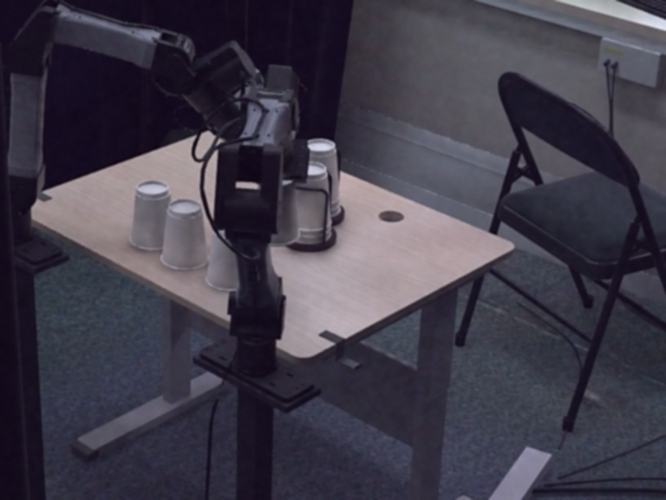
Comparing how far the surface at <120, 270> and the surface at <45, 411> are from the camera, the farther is the surface at <45, 411>.
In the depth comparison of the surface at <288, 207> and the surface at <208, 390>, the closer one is the surface at <288, 207>.
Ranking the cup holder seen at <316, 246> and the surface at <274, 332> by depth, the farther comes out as the cup holder seen at <316, 246>.
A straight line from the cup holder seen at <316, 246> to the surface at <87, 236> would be 0.43 m long.
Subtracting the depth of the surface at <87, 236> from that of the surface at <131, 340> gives 0.90 m.
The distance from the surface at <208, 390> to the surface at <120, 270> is 0.82 m.
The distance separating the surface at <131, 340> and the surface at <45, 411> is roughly 0.36 m.
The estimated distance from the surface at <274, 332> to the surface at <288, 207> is 0.29 m.
